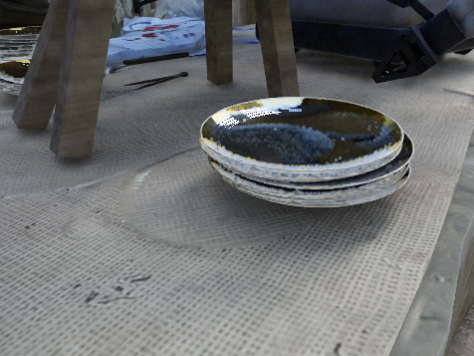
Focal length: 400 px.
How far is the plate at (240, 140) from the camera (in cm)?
40.4
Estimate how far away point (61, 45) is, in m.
0.584
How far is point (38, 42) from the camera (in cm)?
59.4
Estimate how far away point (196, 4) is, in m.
1.527
